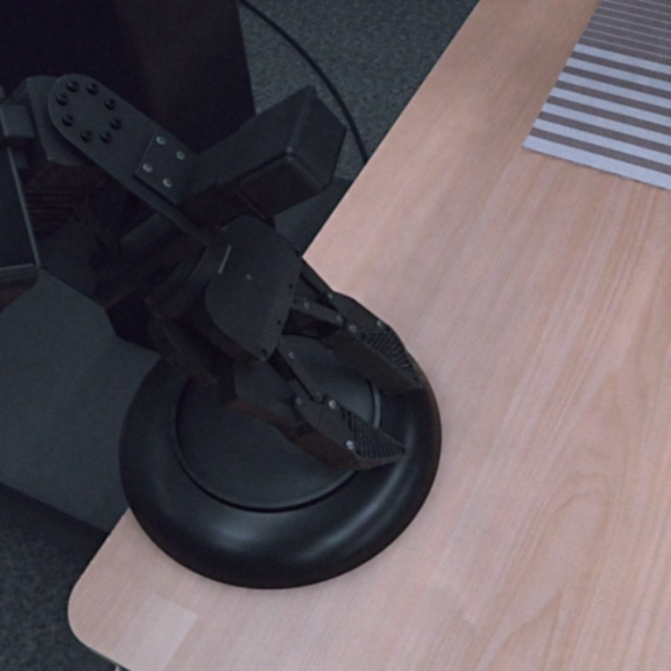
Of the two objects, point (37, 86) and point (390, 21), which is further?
point (390, 21)

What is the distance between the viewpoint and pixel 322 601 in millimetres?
480

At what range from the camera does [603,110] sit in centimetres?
71.0

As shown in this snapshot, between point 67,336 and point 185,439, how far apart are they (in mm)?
523

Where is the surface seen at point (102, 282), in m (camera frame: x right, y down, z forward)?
(-0.122, -0.028, 0.437)

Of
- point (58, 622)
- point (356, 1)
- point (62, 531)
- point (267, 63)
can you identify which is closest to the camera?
point (62, 531)

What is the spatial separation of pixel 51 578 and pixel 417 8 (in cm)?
135.0

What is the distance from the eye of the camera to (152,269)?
40.9 cm

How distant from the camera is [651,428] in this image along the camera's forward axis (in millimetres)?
534

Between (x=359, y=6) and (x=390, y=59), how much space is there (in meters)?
0.20

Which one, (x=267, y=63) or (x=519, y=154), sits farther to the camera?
(x=267, y=63)

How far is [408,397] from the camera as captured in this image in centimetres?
53.5

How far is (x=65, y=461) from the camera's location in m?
0.89

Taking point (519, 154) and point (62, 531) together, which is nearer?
point (519, 154)

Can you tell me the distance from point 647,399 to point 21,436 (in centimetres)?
66.4

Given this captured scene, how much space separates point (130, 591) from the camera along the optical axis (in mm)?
490

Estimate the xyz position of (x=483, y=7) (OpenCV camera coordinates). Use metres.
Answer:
(0.144, -0.319, 0.811)

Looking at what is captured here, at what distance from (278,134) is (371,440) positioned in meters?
0.20

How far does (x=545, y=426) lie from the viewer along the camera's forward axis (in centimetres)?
53.9

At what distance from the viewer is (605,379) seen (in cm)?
55.7

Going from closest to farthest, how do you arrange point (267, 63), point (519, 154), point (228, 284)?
point (228, 284)
point (519, 154)
point (267, 63)

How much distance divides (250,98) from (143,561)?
0.45 metres

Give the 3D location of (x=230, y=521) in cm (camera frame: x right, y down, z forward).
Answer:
(-6.2, 10.9, 48.9)
